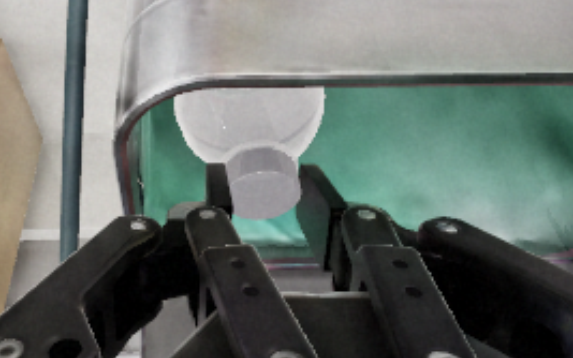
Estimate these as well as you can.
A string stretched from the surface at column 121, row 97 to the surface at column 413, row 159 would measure 20.8 centimetres.
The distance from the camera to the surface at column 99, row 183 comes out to 40.1 centimetres.
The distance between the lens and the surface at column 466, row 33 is 15.8 centimetres.
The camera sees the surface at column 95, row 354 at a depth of 7.5 centimetres.
